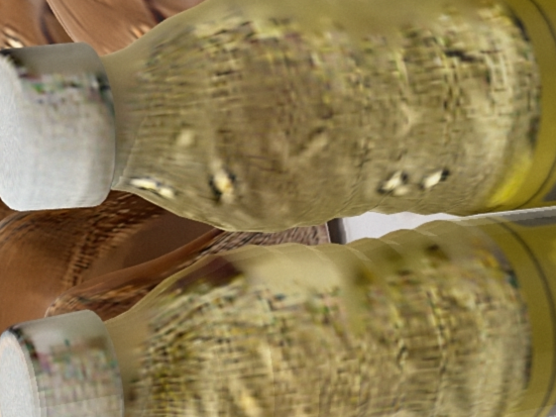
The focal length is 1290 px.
| pixel 1,111 observed depth | 229 millimeters. |
| measured depth of pixel 144,37 | 241 millimeters. |
| straight-line distance the oil bottle located at 467,81 to pixel 144,37 | 62 millimeters. |
| the oil bottle located at 467,81 depth (from camera) | 250 millimeters. |
| pixel 523,371 observed depth | 266 millimeters. |
| foreground pick, pixel 465,19 vs pixel 111,255 | Pixel 465,19. |
| d(pixel 465,19, pixel 1,111) | 92 millimeters. |
